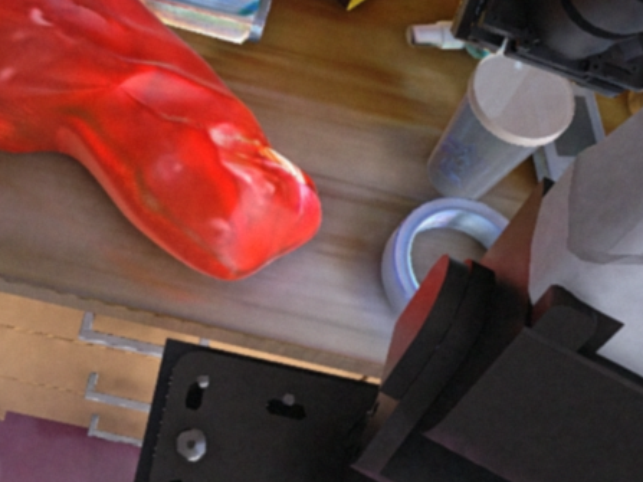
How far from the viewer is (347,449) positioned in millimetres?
325

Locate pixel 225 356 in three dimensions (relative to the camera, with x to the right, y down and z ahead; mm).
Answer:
(-38, 45, 337)

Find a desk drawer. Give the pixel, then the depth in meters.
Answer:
(105, 370), 0.836 meters

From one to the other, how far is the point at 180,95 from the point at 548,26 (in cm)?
21.7

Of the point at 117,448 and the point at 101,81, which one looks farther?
the point at 117,448

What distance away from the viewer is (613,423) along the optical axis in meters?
0.203

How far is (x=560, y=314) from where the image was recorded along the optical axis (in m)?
0.189

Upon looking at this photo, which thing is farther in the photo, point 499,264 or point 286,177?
point 286,177

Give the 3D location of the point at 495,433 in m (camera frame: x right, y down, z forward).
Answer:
(0.042, 0.047, 0.216)

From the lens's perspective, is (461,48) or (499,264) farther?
(461,48)

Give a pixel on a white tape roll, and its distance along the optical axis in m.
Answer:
(479, 213), 0.575 m

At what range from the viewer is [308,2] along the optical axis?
64.5cm

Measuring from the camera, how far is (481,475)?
258 millimetres

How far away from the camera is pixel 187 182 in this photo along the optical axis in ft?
1.649

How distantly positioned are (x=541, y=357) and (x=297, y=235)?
350mm

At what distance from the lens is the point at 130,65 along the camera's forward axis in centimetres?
50.2

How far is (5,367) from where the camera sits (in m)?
0.897

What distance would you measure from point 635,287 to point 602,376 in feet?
0.077

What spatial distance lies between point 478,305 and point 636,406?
1.72 inches
